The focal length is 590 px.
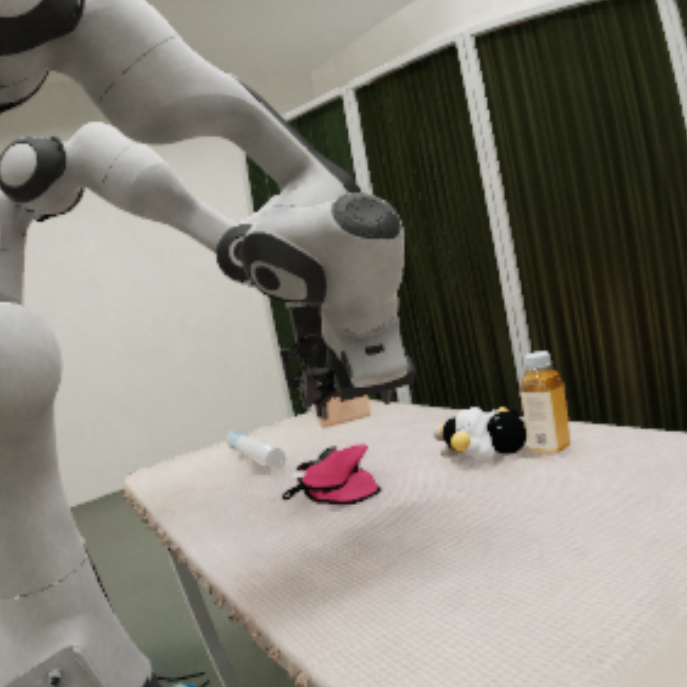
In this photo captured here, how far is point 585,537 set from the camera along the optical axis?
61.8 cm

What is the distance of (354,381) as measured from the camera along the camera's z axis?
644mm

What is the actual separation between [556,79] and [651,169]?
324 mm

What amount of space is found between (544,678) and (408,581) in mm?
240

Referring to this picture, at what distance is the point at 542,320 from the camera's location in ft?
4.655

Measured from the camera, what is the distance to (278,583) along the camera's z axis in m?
0.692

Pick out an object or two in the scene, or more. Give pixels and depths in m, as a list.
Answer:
- pink cloth [349, 488]: 0.942 m

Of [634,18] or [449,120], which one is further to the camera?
[449,120]

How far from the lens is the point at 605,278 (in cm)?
129.6

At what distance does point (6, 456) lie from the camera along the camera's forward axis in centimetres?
43.4

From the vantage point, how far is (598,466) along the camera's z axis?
81.3 centimetres

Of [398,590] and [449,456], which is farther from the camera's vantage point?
[449,456]

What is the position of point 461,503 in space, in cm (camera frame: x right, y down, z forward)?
(16.5, 22.8, 81.0)

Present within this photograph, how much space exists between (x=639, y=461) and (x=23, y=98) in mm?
937

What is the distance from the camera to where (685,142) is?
43.48 inches

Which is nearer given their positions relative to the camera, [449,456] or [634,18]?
[449,456]

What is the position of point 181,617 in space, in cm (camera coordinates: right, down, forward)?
(-66.0, 101.0, 205.0)

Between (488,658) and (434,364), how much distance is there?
4.249 ft
